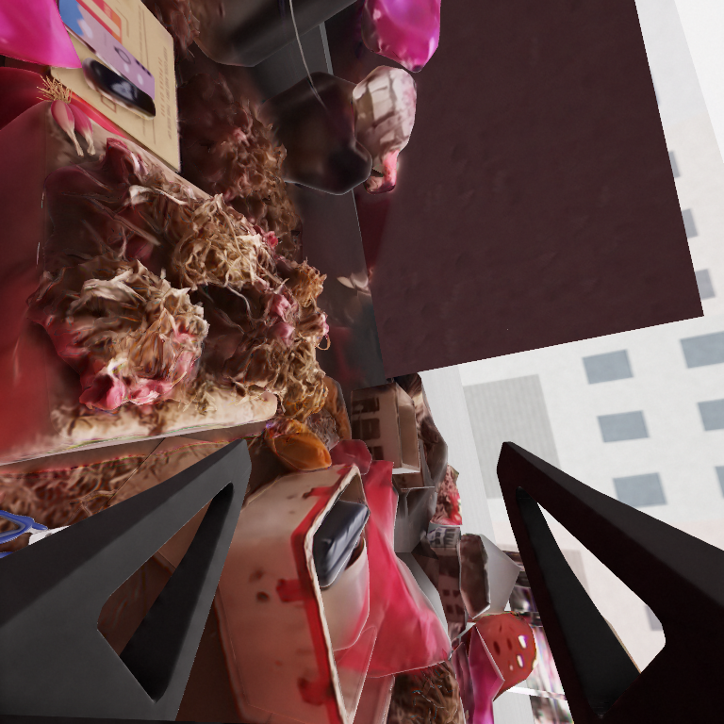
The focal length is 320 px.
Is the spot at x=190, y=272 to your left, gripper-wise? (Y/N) Y
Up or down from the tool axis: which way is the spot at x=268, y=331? down
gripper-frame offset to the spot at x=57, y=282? left by 317 mm, up by 8 mm and forward by 225 mm
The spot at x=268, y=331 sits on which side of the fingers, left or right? left
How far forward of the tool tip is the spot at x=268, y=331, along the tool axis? 354 mm
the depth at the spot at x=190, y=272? 403 mm
